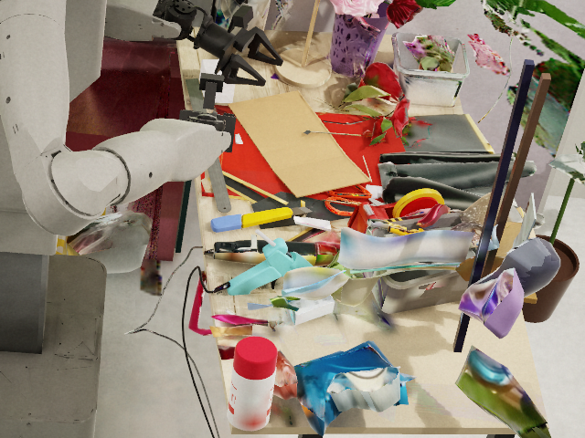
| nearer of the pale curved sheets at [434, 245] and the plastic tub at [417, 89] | the pale curved sheets |
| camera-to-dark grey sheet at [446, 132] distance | 11.2 ft |
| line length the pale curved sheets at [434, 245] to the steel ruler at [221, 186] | 1.7 ft |
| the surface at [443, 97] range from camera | 11.4 ft |
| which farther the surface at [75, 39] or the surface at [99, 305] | the surface at [99, 305] |
